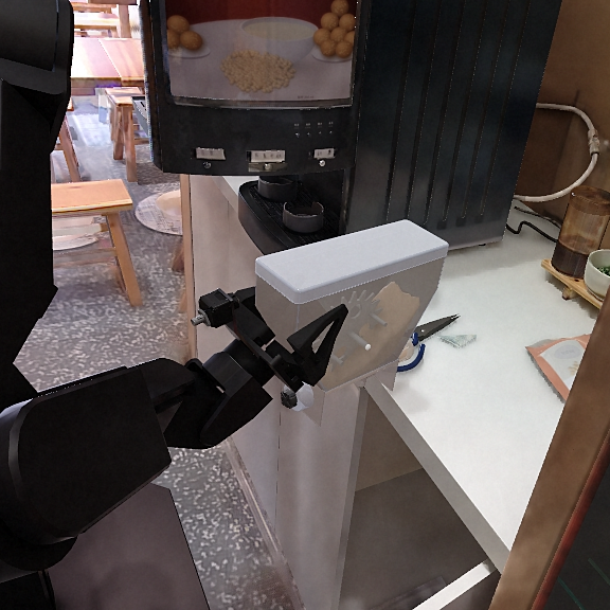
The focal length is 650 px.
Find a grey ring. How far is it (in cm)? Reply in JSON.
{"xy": [281, 186], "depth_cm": 120.1}
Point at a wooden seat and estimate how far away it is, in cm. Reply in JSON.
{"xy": [65, 194], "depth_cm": 233.6}
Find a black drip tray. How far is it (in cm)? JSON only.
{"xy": [253, 213], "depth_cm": 116.8}
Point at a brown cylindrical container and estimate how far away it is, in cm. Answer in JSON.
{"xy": [585, 238], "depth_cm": 112.1}
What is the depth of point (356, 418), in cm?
102.5
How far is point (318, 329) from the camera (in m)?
0.663
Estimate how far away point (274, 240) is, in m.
1.111
